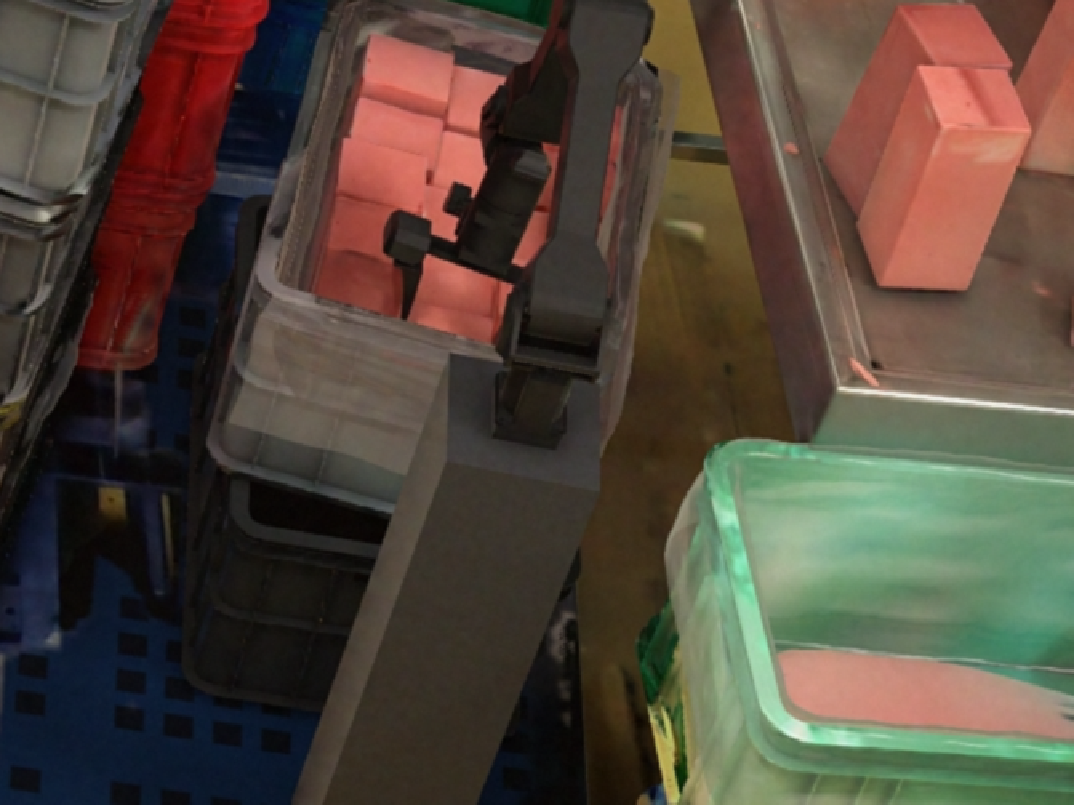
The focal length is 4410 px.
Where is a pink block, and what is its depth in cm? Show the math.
Pixel: (911, 204)
Endpoints: (902, 287), (985, 69)
Size in the image = sqrt((985 - 902)^2 + (287 - 69)^2) = 233 px
Real size: about 22.1 cm
Depth = focal length * real size / size in the image = 4410 * 22.1 / 233 = 418.3 cm
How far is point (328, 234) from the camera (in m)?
4.313
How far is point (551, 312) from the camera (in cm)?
381.8
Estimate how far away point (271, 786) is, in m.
4.374
